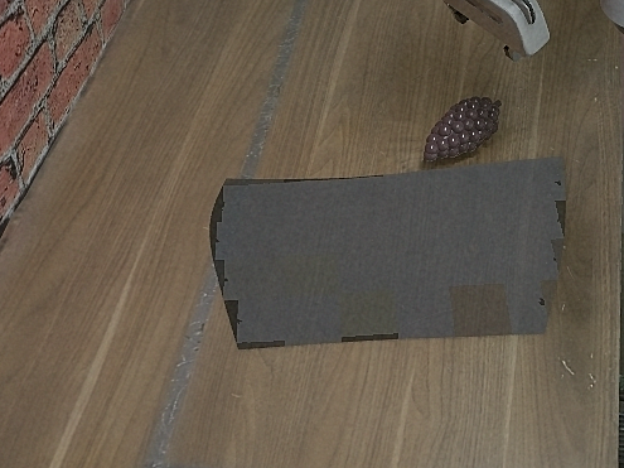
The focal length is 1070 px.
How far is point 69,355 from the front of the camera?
3.911 feet

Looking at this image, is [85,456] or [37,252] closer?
[85,456]

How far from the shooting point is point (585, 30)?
5.014 feet

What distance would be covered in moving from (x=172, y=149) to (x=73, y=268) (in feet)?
0.74

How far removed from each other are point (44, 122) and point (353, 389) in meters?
0.56

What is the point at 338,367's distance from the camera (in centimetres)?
115.3

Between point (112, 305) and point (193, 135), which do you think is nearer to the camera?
point (112, 305)

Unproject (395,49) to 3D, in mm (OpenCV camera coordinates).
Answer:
(119, -263, 1528)

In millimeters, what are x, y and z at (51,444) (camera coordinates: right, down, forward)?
(-271, 219, 1113)

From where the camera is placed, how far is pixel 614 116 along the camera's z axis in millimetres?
1399

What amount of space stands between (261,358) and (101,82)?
0.55 metres

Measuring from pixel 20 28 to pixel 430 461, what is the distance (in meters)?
0.71

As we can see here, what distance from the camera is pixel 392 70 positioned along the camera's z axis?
1497 millimetres

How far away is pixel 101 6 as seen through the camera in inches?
60.35

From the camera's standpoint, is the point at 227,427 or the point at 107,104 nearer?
the point at 227,427

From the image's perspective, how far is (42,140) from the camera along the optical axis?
4.596ft

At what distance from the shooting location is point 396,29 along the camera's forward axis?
1561 mm
